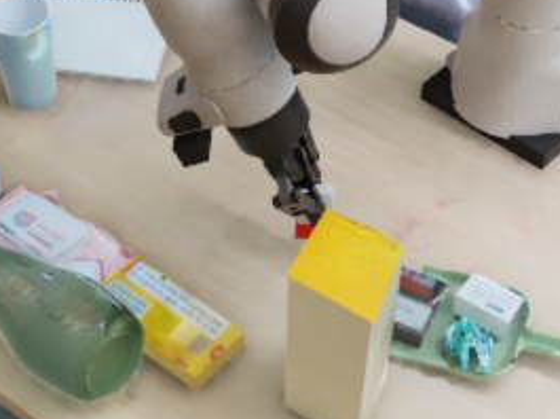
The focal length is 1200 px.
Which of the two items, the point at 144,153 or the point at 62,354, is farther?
the point at 144,153

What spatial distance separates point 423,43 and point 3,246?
1.899 feet

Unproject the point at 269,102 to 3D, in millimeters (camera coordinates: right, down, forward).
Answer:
(-9, -92, 1048)

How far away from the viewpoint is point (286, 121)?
107.6cm

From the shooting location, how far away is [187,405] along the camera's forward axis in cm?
112.1

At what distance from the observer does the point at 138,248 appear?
1251mm

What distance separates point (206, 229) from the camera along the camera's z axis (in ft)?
4.167

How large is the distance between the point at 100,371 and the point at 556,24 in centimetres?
58.3

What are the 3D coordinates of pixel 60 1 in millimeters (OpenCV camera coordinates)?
(-275, -260, 1511)

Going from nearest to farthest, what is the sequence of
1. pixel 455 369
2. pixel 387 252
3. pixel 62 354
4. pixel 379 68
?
pixel 387 252 → pixel 62 354 → pixel 455 369 → pixel 379 68

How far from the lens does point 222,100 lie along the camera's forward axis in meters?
1.040

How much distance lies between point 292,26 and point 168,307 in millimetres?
362

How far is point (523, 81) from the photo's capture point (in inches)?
51.03

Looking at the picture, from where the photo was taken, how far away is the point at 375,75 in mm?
1439

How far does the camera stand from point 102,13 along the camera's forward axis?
1494 millimetres

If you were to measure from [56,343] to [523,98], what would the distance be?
57.8 cm

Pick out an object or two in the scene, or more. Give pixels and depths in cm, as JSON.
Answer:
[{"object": "yellow box", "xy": [172, 343], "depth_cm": 114.0}, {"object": "green bottle", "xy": [70, 356], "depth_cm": 104.9}]

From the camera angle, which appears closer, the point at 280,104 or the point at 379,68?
the point at 280,104
